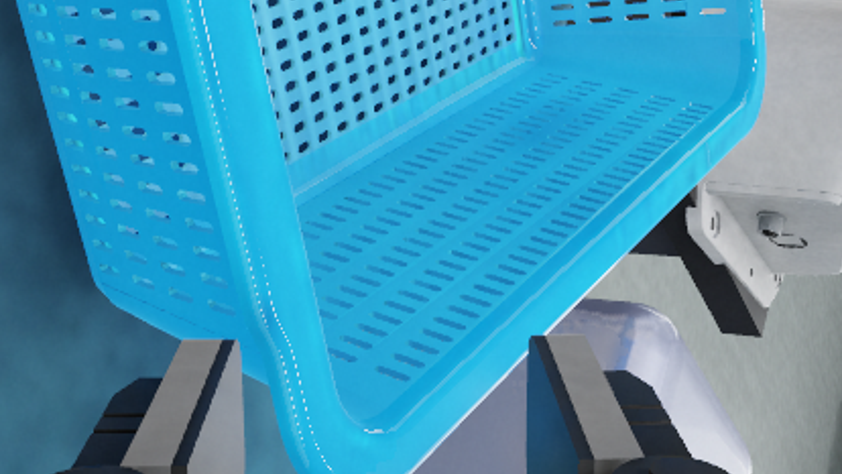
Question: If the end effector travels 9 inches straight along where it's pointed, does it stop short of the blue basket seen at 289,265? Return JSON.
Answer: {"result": false}

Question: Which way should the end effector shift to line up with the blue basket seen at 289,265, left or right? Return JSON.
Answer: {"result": "left"}

